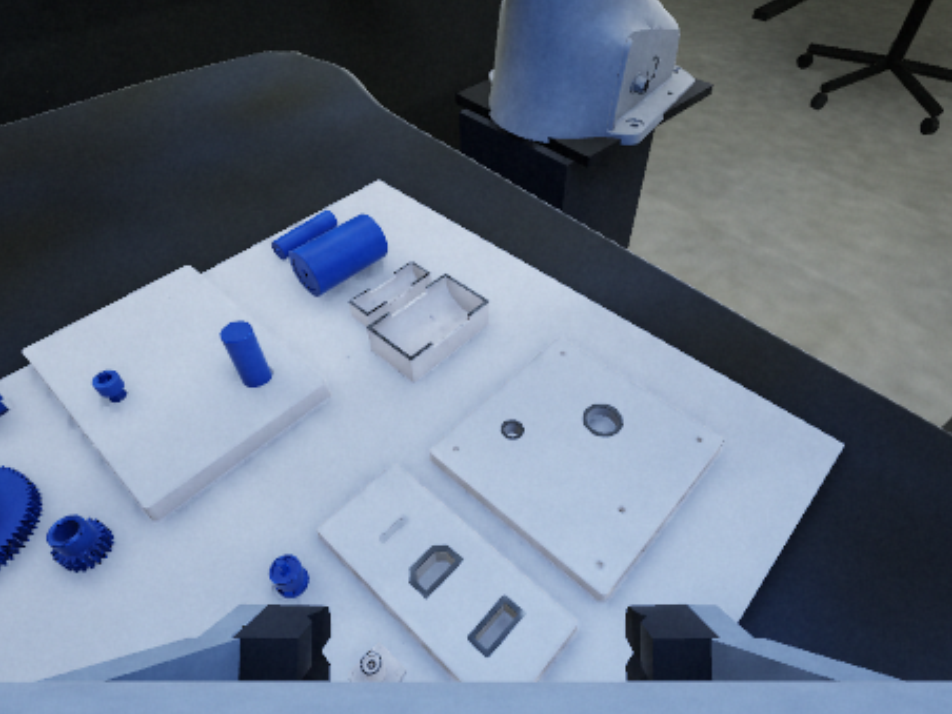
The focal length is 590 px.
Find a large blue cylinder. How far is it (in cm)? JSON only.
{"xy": [319, 270], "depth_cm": 37.2}
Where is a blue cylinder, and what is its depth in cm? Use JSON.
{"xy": [251, 371], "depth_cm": 31.6}
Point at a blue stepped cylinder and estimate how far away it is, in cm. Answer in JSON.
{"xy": [283, 571], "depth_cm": 25.5}
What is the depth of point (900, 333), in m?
1.42
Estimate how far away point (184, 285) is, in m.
0.38
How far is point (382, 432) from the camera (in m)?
0.32
